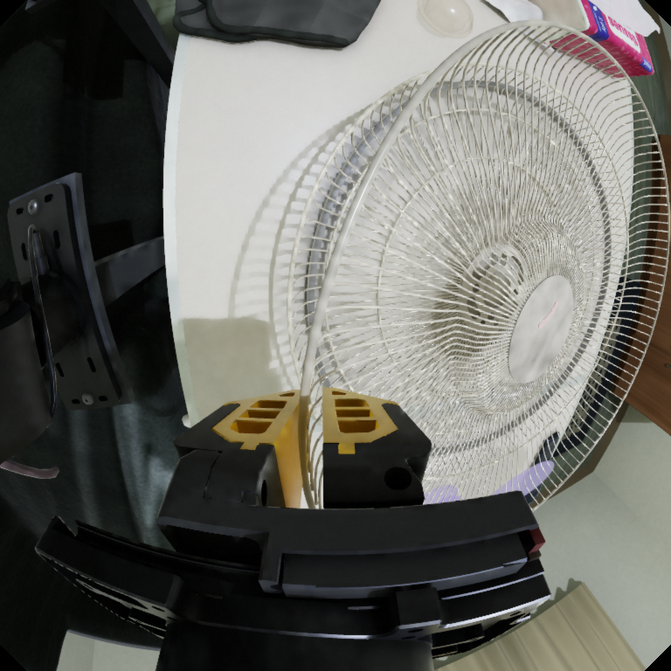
The depth of the spot at pixel (x=147, y=35) exceeds that of the spot at pixel (x=351, y=166) by 2.6 in.
The distance separating the wire fan grille near (x=539, y=335) and the spot at pixel (x=148, y=169) is roughly 25.7 in.
Of the spot at pixel (x=145, y=410) and the spot at pixel (x=339, y=197), the one in front from the camera's view is the spot at pixel (x=339, y=197).
The direct distance between the spot at pixel (x=121, y=501) and the spot at pixel (x=351, y=166) works out to 28.6 in.
